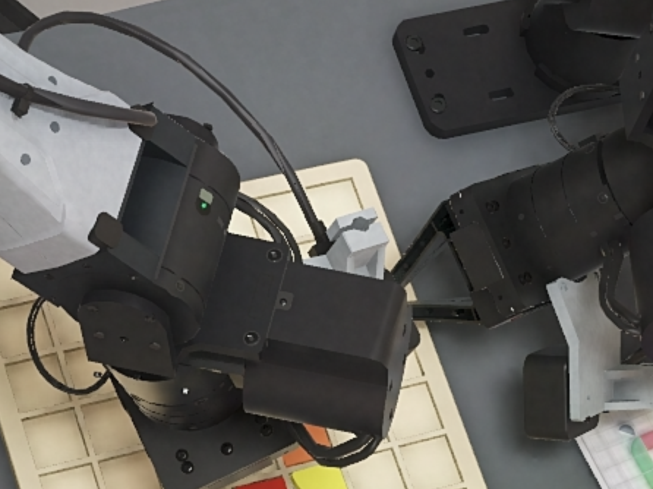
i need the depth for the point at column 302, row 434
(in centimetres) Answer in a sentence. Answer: I'd estimate 105.1 cm.
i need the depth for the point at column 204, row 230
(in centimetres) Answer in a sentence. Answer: I'd estimate 96.3 cm.
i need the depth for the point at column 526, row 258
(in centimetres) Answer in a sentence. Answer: I'd estimate 122.6 cm.
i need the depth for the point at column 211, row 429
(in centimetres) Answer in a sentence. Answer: I'd estimate 111.5 cm.
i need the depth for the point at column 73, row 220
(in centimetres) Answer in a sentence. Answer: I'd estimate 92.1 cm.
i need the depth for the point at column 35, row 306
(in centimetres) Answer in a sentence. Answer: I'd estimate 107.5 cm.
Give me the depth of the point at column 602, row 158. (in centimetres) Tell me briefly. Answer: 121.2 cm from the camera.
